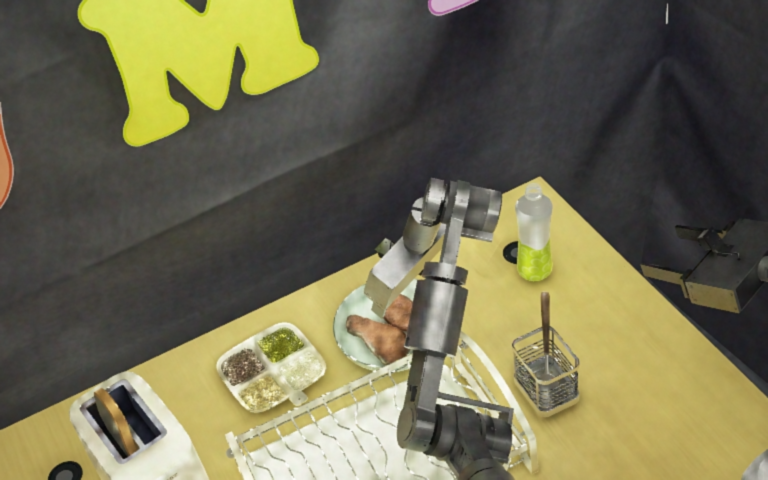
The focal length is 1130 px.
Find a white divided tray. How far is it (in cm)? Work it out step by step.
Location: (253, 363)
Edge pixels: (235, 397), (312, 345)
Size in the image = √((312 - 235)² + (397 - 345)²) = 93 px
Actual size ≈ 16.4 cm
Distance from the camera = focal length · actual size / size in the image = 1130 · 16.4 / 93 = 199.3 cm
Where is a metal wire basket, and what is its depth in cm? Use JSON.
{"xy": [527, 385], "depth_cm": 184.3}
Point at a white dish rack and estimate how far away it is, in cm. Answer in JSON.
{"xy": [239, 461], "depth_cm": 169.7}
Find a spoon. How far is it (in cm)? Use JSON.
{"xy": [545, 328], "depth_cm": 183.7}
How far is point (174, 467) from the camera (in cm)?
166.8
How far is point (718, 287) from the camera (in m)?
1.666
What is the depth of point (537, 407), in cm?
183.3
